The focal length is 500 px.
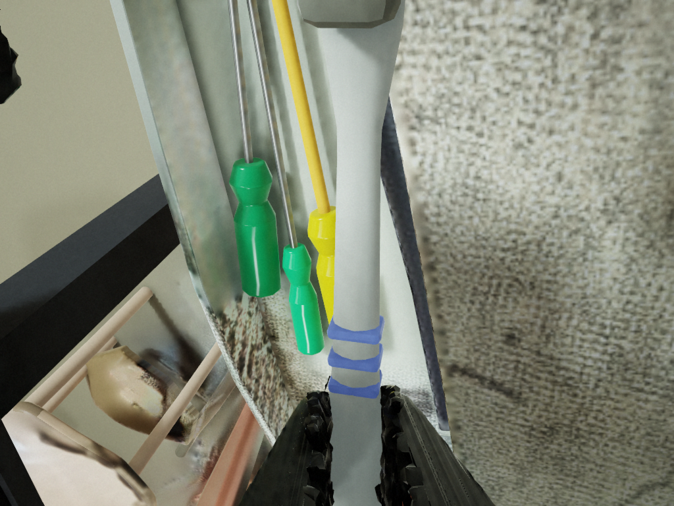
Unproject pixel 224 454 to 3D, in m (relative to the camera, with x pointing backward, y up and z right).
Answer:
(-1.245, -0.499, -0.278)

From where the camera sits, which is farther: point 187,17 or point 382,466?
point 187,17

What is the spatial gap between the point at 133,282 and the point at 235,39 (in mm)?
227

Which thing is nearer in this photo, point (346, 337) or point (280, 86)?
point (346, 337)

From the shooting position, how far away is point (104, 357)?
1.288m

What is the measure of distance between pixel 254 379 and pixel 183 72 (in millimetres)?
176

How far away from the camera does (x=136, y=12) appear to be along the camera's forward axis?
0.665 feet

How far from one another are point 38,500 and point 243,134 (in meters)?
0.238

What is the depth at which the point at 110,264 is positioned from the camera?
0.352 m

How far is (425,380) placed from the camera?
31.0cm

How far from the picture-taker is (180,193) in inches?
9.15

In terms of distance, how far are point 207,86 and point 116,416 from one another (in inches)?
49.17

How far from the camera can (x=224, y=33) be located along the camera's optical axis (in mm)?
232

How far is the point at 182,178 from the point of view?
0.234 meters

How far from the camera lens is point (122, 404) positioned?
1250 mm

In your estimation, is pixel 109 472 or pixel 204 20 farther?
pixel 109 472

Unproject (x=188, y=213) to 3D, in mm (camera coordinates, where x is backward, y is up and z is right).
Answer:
(-239, 19, -71)

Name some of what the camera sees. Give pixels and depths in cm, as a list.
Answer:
- yellow screwdriver (324, 246): 25.4 cm
- green screwdriver (314, 338): 29.4 cm
